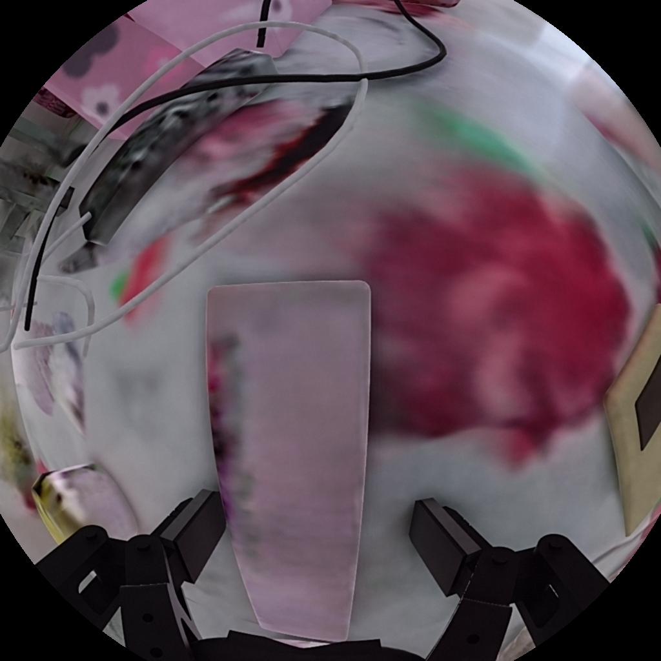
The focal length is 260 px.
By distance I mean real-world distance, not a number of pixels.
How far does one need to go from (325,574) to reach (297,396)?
0.245 feet

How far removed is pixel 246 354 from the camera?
71mm

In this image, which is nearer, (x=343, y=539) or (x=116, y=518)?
(x=343, y=539)

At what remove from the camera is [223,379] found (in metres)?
0.072

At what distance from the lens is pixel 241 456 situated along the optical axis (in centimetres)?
7.1

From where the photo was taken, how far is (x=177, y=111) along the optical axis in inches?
3.28

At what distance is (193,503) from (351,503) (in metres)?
0.058

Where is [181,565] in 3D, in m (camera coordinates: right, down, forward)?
(-0.047, 0.074, 0.048)

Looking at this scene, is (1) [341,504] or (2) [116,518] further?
(2) [116,518]

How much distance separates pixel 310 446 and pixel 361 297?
43 millimetres

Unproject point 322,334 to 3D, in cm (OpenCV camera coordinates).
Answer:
(-0.2, 0.1, 6.8)

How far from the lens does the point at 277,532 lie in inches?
2.75

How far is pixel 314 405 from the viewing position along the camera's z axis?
68 mm

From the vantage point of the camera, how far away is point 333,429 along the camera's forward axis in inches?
2.65

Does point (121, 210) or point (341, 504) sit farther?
point (121, 210)

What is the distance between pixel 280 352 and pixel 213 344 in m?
0.022

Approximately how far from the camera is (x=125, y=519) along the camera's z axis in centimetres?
9.5
